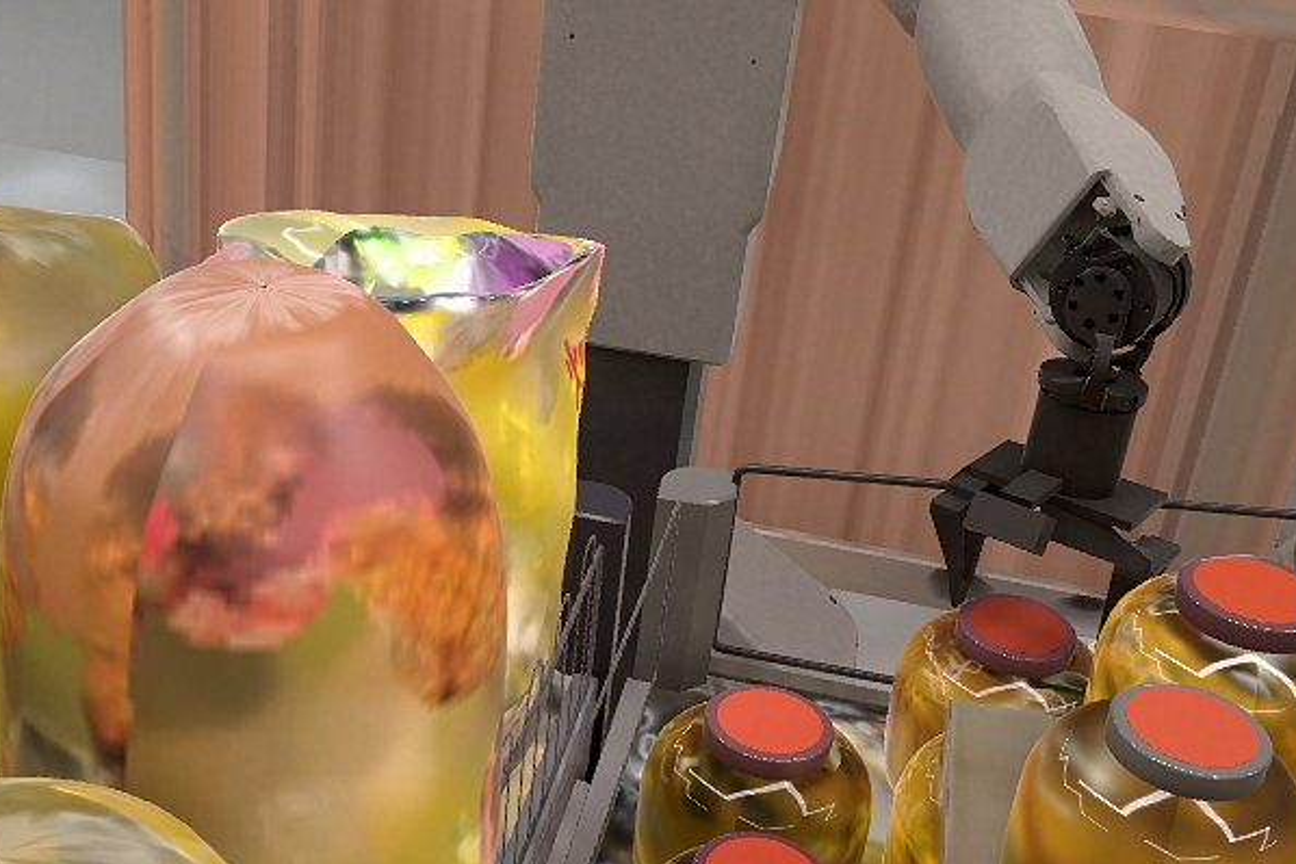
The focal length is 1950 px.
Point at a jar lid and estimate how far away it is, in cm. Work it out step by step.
Position in the image: (1002, 622)
Opposite edges: (956, 621), (1074, 650)
Apparent span = √((1074 − 956)² + (650 − 621)²) = 122 px
Real span ≈ 7.2 cm
Depth = focal length × real span / apparent span = 1950 × 7.2 / 122 = 115.1 cm
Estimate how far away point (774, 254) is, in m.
2.56
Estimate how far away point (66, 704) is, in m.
0.89
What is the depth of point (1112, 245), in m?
1.08
